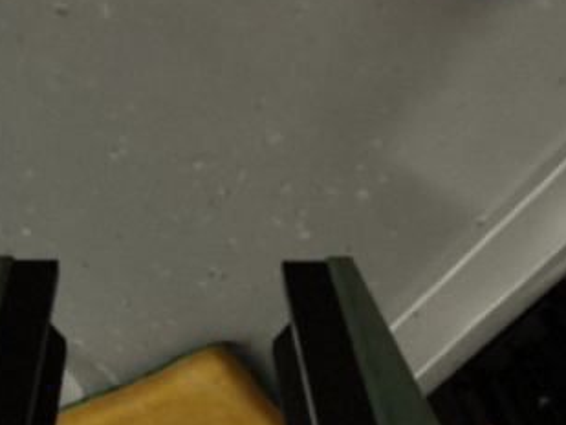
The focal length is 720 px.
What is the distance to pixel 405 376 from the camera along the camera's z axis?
0.103 metres

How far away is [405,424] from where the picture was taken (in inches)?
3.78

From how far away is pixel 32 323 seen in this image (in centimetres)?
10.4

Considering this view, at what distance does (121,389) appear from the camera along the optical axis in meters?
0.359

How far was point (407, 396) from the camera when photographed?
100 millimetres

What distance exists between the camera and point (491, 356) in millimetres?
981

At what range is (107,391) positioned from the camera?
1.192ft

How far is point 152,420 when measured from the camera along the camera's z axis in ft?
1.172

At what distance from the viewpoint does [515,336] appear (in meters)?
0.965
